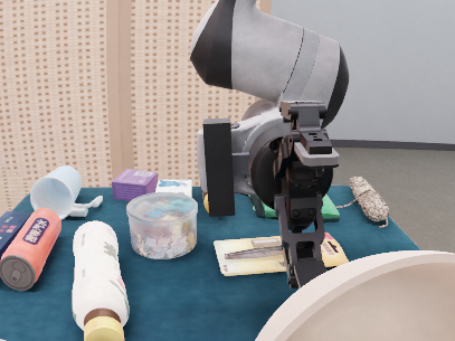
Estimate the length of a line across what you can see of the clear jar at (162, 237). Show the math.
Real size ~ 9.8 cm
Opposite edges: (130, 239), (196, 236)
Apparent size = sqrt((196 - 130)**2 + (239 - 236)**2) = 66 px
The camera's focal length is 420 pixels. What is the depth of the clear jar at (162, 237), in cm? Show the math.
Distance = focal length * real size / apparent size = 420 * 9.8 / 66 = 62.4 cm
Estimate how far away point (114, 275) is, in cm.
44.0
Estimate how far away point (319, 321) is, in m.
0.170
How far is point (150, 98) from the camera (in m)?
1.136
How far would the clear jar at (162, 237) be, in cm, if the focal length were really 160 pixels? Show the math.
Distance = focal length * real size / apparent size = 160 * 9.8 / 66 = 23.8 cm
